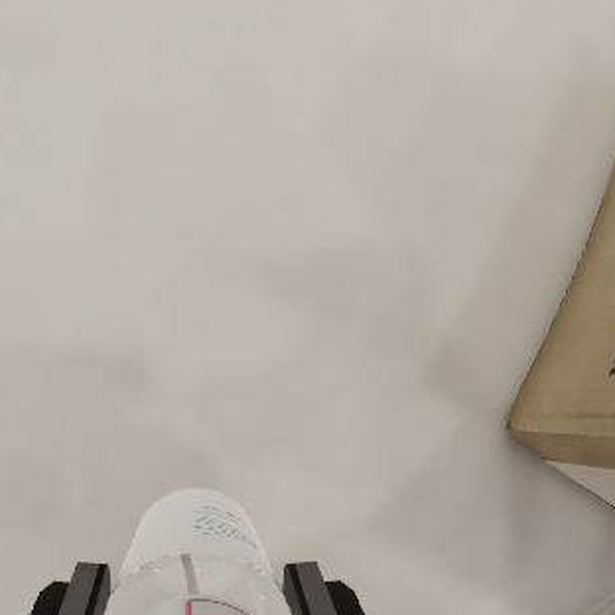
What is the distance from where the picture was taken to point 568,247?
14.97 inches

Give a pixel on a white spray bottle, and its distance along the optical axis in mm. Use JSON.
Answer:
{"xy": [182, 527], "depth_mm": 136}

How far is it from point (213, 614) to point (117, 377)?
0.239 metres

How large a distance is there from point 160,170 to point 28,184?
8.1cm

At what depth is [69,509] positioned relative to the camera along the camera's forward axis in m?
0.302

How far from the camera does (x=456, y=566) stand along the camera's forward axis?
33.8 centimetres

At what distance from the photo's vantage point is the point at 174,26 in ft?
1.148

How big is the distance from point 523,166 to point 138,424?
29.5 cm

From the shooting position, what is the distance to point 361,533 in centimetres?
33.1

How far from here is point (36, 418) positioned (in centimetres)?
30.4

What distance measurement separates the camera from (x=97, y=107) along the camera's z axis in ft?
1.094

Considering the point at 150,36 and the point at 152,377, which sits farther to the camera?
the point at 150,36

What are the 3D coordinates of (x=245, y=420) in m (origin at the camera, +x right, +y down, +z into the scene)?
(-0.033, 0.063, 0.327)

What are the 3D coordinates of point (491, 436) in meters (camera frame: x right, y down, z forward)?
(0.114, 0.081, 0.352)

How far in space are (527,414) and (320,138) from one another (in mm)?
209

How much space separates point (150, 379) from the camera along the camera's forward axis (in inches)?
12.59
